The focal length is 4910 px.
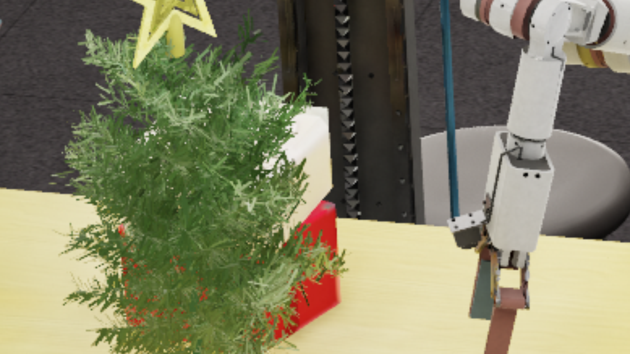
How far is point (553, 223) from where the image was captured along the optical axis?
5.620 meters

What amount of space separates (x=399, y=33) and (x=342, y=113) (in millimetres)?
125

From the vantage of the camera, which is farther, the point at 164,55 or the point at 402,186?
the point at 402,186

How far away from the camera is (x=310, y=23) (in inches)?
205.81

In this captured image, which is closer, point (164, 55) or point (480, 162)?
point (164, 55)

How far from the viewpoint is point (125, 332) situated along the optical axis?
14.872ft

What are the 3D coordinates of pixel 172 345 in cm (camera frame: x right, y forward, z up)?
(-13.3, 457.8, -15.7)

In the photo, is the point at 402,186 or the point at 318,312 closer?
the point at 318,312

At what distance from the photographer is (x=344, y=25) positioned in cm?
518.0

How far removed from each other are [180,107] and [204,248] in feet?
0.428

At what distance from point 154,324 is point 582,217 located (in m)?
1.177

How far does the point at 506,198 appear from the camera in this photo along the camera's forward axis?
14.399 ft

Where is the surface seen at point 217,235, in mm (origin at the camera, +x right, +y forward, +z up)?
(-88, 4471, -53)

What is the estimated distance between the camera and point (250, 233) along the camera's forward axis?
4.447 m

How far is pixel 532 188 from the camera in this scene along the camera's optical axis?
4.384 meters

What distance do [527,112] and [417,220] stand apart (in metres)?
0.893

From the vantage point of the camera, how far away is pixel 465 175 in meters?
5.738
